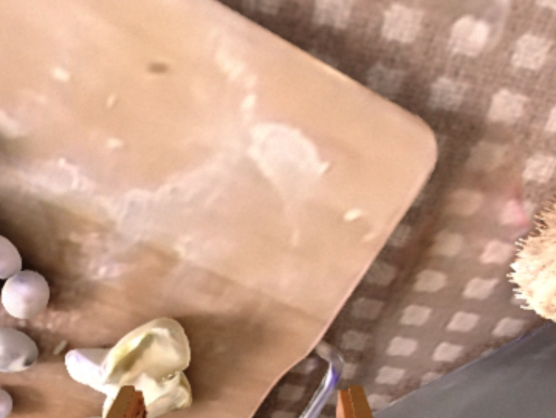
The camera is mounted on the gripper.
(1) what is distance of the spot at 152,123 to the camera
A: 7 cm B: 14 cm
Solution: B: 14 cm
(2) Which is at a greater distance from the camera, the spot at 228,352 or the spot at 217,99?
A: the spot at 228,352 B: the spot at 217,99
Solution: A: the spot at 228,352
(3) Need the camera-distance difference: the spot at 318,403 minus the spot at 260,163.
A: 5 cm B: 3 cm
Solution: A: 5 cm
(4) In the actual world, the spot at 217,149 is how far from the spot at 228,352?
A: 15 cm B: 9 cm
Solution: B: 9 cm
